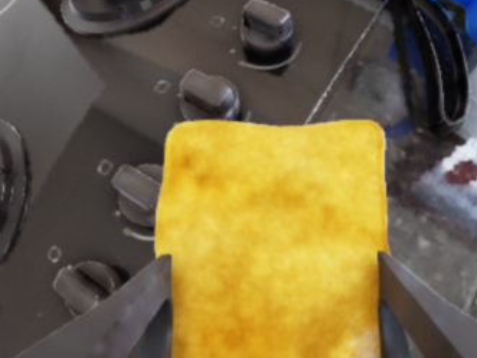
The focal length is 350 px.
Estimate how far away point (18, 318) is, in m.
0.202
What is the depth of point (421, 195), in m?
0.221
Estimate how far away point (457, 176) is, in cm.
22.4
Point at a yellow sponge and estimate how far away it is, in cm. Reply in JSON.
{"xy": [300, 280], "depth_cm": 9.9}
